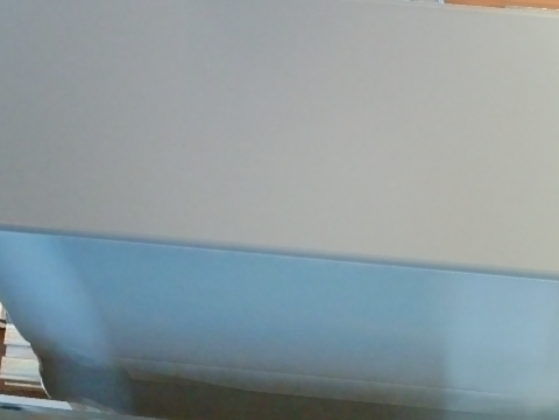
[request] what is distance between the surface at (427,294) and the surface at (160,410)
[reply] 37 centimeters
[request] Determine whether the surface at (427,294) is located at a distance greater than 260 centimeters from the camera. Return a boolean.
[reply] false
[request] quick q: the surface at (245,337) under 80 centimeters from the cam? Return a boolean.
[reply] false
